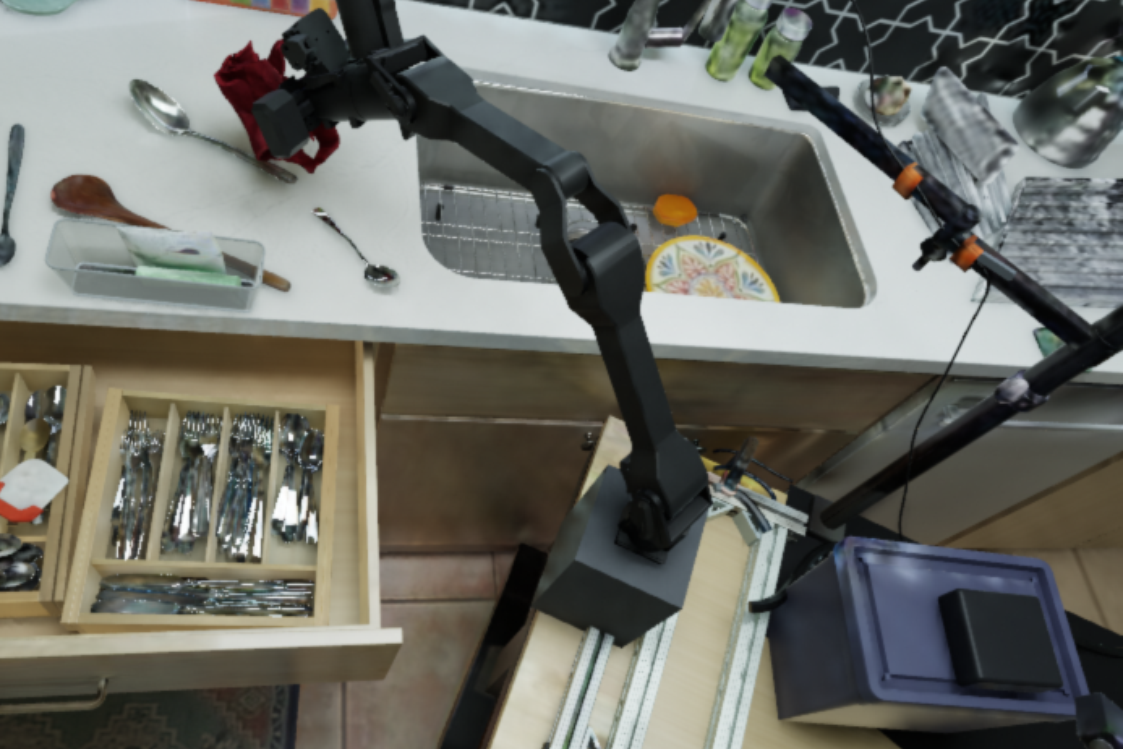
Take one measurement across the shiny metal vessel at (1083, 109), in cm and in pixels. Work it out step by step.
Physical size ≈ 16.0 cm
Endpoints: (1051, 78), (1113, 139)
Apparent size = √((1113 - 1051)² + (139 - 78)²) = 87 px
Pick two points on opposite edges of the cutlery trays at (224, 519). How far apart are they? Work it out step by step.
Physical size ≈ 29.9 cm
Endpoints: (82, 509), (333, 528)
Apparent size = √((333 - 82)² + (528 - 509)²) = 252 px
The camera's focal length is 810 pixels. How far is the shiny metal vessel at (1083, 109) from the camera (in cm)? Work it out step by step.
Distance from the camera = focal length · physical size / apparent size = 810 · 16.0 / 87 = 149.0 cm
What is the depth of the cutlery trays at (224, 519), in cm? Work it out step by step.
Distance from the camera = focal length · physical size / apparent size = 810 · 29.9 / 252 = 96.1 cm
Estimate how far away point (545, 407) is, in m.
1.289
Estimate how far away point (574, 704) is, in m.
1.047
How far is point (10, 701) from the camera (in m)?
1.544
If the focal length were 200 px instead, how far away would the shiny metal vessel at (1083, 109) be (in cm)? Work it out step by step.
Distance from the camera = focal length · physical size / apparent size = 200 · 16.0 / 87 = 36.8 cm
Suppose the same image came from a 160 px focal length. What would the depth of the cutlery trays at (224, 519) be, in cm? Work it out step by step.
Distance from the camera = focal length · physical size / apparent size = 160 · 29.9 / 252 = 19.0 cm
